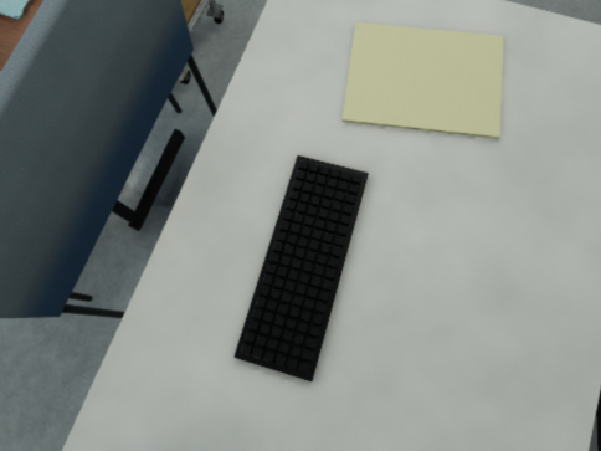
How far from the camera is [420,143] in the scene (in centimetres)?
77.5

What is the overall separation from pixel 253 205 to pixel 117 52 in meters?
0.42

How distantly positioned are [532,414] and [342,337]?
307 mm

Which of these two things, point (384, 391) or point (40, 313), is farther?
point (40, 313)

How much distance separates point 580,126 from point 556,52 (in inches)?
6.00

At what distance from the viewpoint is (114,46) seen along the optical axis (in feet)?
2.71

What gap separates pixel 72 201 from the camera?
878mm

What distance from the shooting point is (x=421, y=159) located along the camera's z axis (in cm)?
76.7

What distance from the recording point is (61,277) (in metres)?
0.96

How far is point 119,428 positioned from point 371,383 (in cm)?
40.3

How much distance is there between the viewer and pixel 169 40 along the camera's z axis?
1031 millimetres

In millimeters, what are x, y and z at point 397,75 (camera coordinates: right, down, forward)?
(182, -280, 803)

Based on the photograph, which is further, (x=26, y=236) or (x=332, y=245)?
(x=26, y=236)

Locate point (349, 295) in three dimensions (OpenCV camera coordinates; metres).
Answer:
(0.081, 0.115, 0.713)

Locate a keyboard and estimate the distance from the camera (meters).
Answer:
[322,234], 0.723 meters

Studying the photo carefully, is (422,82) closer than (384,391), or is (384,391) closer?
(384,391)

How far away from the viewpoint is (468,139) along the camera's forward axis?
77.3 cm

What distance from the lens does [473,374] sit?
67.4 centimetres
